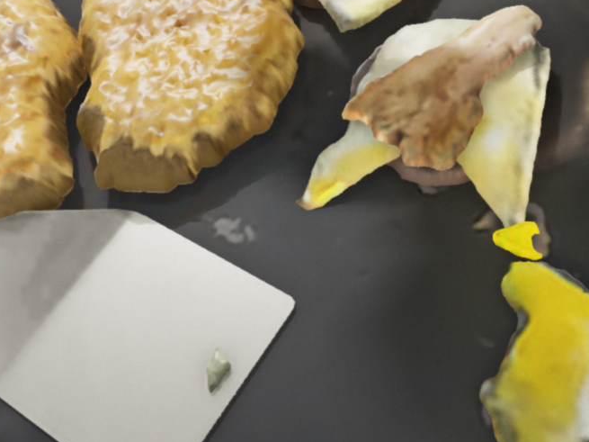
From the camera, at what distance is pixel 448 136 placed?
1.213 feet

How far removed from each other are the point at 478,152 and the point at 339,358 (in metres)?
0.117

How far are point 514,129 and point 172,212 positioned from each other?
0.585 ft

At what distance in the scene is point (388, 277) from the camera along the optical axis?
0.370 metres

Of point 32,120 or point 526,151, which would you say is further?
point 32,120

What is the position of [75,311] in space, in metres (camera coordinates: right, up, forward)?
(-0.104, -0.043, 0.398)

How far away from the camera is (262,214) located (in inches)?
15.81

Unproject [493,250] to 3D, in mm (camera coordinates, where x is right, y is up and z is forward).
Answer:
(93, -14, 364)

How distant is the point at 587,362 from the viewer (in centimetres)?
32.6

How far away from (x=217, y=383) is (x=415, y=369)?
0.089m

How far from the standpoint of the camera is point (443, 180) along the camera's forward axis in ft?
1.242

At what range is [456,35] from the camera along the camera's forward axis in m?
0.405

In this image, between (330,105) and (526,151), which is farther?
(330,105)

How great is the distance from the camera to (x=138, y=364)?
377 millimetres

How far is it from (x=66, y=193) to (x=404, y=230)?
0.577ft

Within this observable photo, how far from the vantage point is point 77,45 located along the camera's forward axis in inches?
18.15

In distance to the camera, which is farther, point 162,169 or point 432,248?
point 162,169
